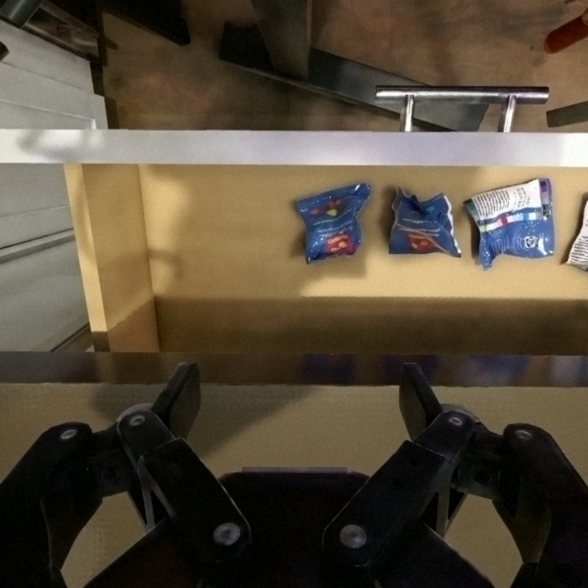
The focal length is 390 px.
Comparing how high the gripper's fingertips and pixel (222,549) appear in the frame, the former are higher.
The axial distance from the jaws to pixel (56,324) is 14 cm.
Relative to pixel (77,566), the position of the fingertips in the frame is higher.
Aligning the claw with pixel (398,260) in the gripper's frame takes 9 cm right and 0 cm up.
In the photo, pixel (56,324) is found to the left of the gripper.
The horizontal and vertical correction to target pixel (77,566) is 15 cm left and 17 cm down.
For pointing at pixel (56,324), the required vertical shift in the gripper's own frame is down.
